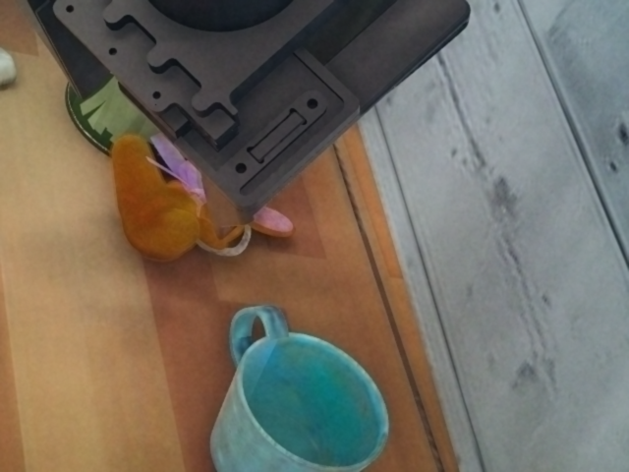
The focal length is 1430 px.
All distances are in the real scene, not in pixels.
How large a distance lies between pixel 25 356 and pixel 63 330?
0.068ft

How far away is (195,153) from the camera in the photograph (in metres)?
0.437

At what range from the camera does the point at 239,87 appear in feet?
1.398

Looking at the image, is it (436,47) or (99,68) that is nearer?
(436,47)

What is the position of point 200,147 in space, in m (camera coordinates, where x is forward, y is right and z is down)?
(0.440, -0.035, -0.027)

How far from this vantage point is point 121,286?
553 mm

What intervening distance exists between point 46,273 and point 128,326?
0.037 metres

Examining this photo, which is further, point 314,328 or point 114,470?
point 314,328

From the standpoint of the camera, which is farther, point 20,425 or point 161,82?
point 20,425

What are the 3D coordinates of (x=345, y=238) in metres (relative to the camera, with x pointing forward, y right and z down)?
(0.634, 0.014, 0.001)

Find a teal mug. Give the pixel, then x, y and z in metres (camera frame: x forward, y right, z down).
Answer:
[273, 424], at (0.536, -0.015, 0.070)

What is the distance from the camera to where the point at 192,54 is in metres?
0.428

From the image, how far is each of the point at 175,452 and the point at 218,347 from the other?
0.187 feet

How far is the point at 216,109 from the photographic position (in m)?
0.429

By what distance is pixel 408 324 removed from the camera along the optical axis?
61.4 cm

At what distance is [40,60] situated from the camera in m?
0.621

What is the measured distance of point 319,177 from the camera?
25.79 inches

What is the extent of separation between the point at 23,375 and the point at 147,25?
0.468 feet
